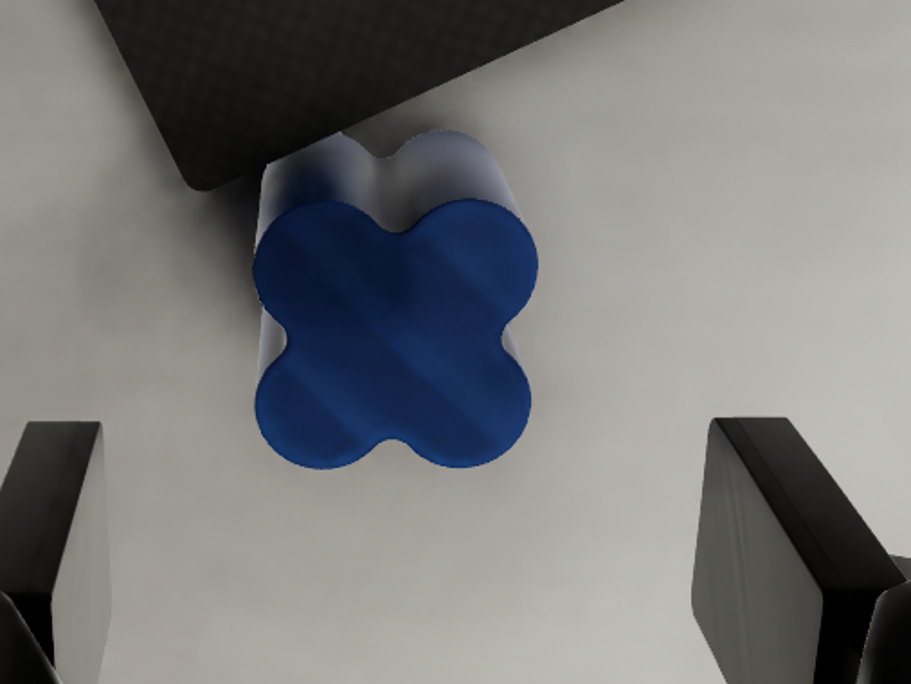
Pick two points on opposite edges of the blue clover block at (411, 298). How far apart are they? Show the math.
Physical span ≈ 3.3 cm
Endpoints: (261, 301), (529, 297)
Apparent span = √((529 - 261)² + (301 - 297)²) = 268 px
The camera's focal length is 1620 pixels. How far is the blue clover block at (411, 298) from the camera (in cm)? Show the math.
Distance = focal length · physical span / apparent span = 1620 · 3.3 / 268 = 19.9 cm
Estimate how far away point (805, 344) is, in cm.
24.8
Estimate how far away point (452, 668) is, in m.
0.270
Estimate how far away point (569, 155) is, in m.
0.237
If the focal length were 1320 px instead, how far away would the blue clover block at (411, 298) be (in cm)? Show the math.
Distance = focal length · physical span / apparent span = 1320 · 3.3 / 268 = 16.3 cm
